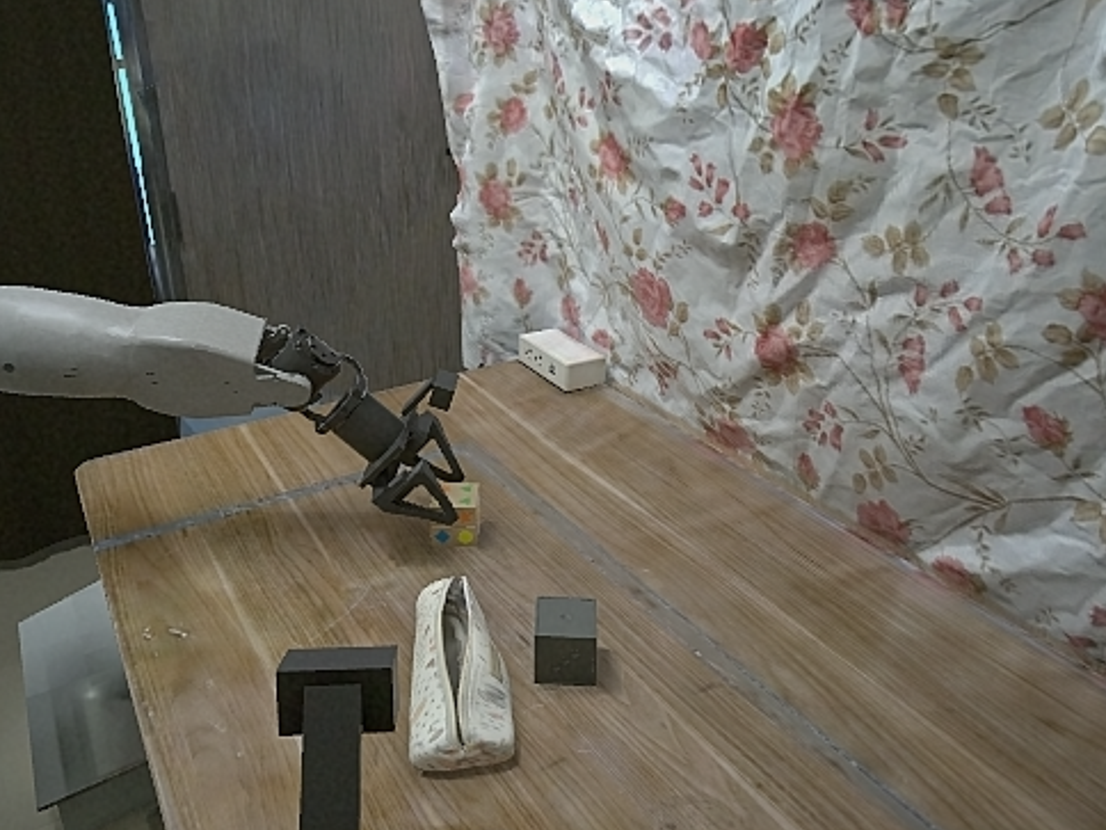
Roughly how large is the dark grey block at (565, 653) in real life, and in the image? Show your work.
Real size ≈ 7.4 cm
Endpoints: (565, 597), (565, 685)
Size in the image = 685 - 597 = 88 px
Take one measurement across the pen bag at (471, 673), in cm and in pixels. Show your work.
Real size ≈ 8.3 cm
Endpoints: (413, 673), (509, 673)
Size in the image = 509 - 413 = 96 px
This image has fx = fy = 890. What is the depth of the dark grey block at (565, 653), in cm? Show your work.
Depth = focal length * real size / size in the image = 890 * 7.4 / 88 = 74.8 cm
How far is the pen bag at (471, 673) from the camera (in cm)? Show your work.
Depth = focal length * real size / size in the image = 890 * 8.3 / 96 = 76.9 cm
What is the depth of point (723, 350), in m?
1.055
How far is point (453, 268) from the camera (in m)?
2.842
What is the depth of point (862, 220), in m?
0.865
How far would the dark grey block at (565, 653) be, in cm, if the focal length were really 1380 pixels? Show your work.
Depth = focal length * real size / size in the image = 1380 * 7.4 / 88 = 116.0 cm
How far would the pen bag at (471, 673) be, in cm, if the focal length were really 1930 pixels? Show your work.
Depth = focal length * real size / size in the image = 1930 * 8.3 / 96 = 166.9 cm
